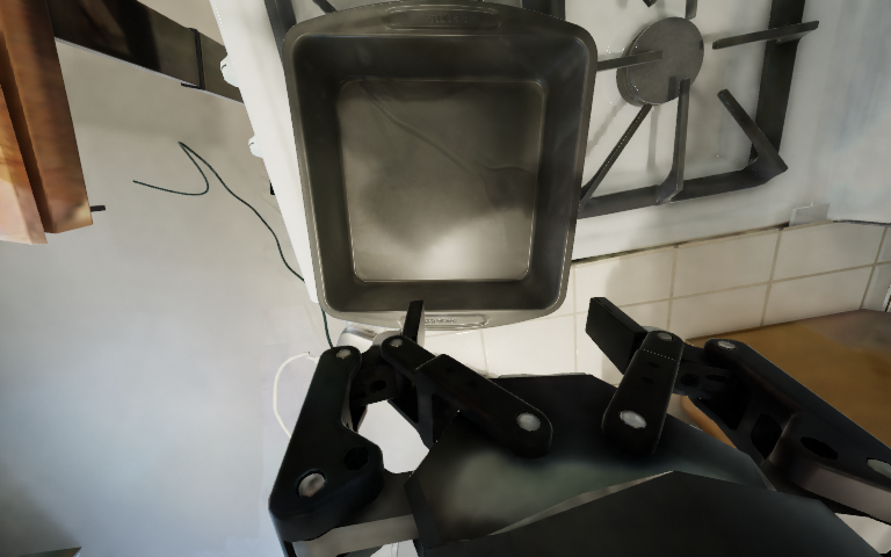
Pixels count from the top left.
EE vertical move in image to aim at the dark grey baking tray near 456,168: up
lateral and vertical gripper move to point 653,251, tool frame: right: 0.198 metres, then down: 0.016 metres
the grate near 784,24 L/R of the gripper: right
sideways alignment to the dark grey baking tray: left: 0.020 metres
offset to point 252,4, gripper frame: left: 0.195 metres, then up: 0.201 metres, then forward: 0.170 metres
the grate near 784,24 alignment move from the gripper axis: right: 0.275 metres, then up: 0.190 metres
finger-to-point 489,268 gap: 0.134 metres
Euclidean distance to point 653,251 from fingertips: 0.254 metres
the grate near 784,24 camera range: 0.270 metres
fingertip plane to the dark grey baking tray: 0.135 metres
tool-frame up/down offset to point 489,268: down: 0.026 metres
